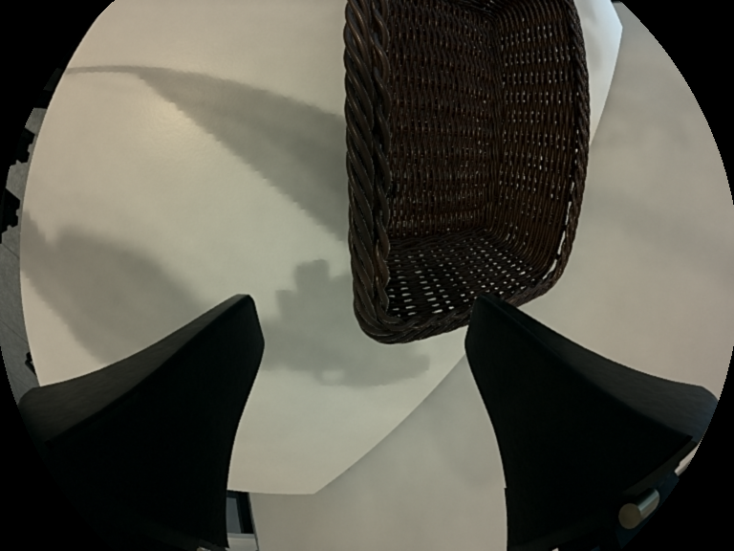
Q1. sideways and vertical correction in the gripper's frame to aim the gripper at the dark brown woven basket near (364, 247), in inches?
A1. The in-plane displacement from the gripper axis to the dark brown woven basket near (364, 247) amounts to 0.1 in to the left and 0.5 in up.

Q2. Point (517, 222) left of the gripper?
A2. no

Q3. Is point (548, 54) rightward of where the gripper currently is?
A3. yes

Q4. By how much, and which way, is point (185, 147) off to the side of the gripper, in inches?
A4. The off-center distance of point (185, 147) from the gripper centerline is 4.8 in to the left.

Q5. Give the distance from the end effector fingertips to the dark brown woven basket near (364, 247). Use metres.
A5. Right now, the dark brown woven basket near (364, 247) is 0.041 m from the gripper tips.

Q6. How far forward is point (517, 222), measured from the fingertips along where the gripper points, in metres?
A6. The approach-axis offset between the TCP and point (517, 222) is 0.147 m.

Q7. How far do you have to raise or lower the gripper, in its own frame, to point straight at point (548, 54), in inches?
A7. The TCP, moving up or down in the gripper frame to center on point (548, 54), needs to go 6.5 in up.

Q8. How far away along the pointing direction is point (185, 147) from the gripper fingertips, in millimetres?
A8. The along-axis distance from the fingertips to point (185, 147) works out to 88 mm.

